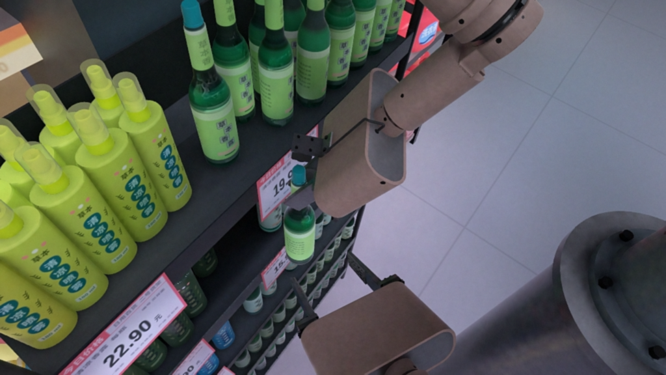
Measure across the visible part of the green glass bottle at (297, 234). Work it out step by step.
True size: about 4.7 cm
Endpoints: (284, 234), (314, 234)
Size in the image = 314 - 284 = 30 px
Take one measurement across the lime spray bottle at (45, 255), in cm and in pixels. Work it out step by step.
True size: about 5.0 cm
Endpoints: (29, 279), (61, 232)
Size in the image = sqrt((61 - 29)^2 + (279 - 232)^2) = 57 px
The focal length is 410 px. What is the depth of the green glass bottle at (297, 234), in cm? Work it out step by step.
Distance from the camera = focal length * true size / size in the image = 410 * 4.7 / 30 = 64.2 cm
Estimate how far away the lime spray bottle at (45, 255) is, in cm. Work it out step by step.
Distance from the camera = focal length * true size / size in the image = 410 * 5.0 / 57 = 36.0 cm
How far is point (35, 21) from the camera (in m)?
0.52
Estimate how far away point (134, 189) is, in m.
0.45
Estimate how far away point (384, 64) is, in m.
0.73
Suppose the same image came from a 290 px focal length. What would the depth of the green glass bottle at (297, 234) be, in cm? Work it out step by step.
Distance from the camera = focal length * true size / size in the image = 290 * 4.7 / 30 = 45.4 cm
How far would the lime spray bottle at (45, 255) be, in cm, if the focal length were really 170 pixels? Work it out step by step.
Distance from the camera = focal length * true size / size in the image = 170 * 5.0 / 57 = 14.9 cm
